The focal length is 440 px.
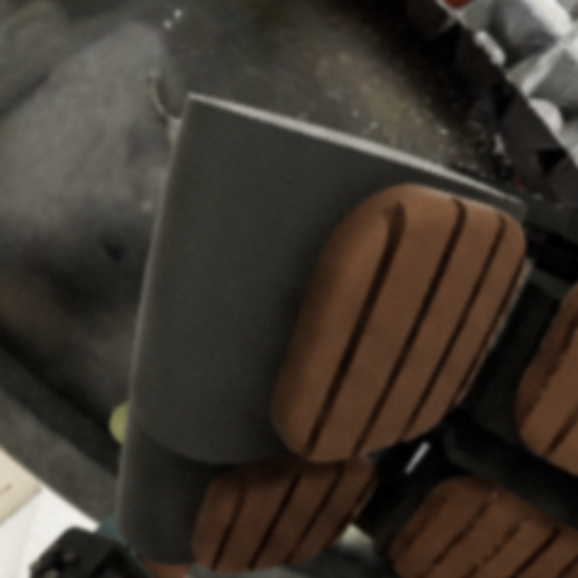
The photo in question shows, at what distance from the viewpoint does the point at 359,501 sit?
0.039 m

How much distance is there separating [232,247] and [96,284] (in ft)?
0.533

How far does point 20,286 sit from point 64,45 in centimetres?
10.7

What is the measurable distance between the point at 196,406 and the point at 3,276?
190 millimetres

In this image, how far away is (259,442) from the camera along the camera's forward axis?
2.6 centimetres

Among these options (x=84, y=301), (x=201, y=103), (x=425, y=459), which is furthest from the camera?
(x=84, y=301)

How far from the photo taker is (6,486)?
3.004 ft

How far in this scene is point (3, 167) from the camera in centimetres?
16.4

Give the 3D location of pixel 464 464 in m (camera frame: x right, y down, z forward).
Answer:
(0.017, 0.018, 0.039)

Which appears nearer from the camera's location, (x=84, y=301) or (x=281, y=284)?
(x=281, y=284)

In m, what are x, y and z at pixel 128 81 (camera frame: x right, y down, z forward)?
(-0.067, -0.081, 0.155)

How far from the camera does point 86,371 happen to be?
168 mm

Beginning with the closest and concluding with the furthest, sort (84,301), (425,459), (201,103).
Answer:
(201,103) < (425,459) < (84,301)

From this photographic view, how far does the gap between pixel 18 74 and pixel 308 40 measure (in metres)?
0.135

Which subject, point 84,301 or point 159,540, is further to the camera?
point 84,301

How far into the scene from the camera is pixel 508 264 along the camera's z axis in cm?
2.5

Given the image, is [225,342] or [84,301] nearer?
[225,342]

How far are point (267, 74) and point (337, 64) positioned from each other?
1.06 inches

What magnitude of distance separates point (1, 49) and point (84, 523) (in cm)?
138.9

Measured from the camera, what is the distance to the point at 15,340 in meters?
0.171

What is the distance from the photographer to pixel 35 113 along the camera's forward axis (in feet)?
0.526

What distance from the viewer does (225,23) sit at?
14.9cm

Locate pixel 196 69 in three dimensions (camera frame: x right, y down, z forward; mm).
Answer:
(-37, -83, 152)
